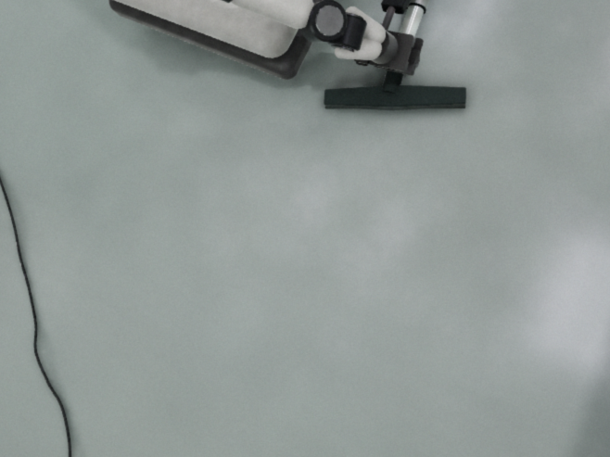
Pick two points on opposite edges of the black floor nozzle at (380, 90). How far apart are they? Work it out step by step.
True size ≈ 27.3 cm
Edge pixels: (324, 90), (466, 90)
Size in pixels = 466 - 324 = 142 px
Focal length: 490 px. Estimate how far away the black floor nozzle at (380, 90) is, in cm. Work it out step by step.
Depth = focal length × true size / size in pixels = 490 × 27.3 / 142 = 94.2 cm
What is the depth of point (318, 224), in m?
0.987
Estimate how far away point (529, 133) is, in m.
0.914
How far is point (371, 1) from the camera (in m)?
1.059
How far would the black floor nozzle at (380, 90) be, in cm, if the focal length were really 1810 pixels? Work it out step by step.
Depth = focal length × true size / size in pixels = 1810 × 27.3 / 142 = 348.0 cm
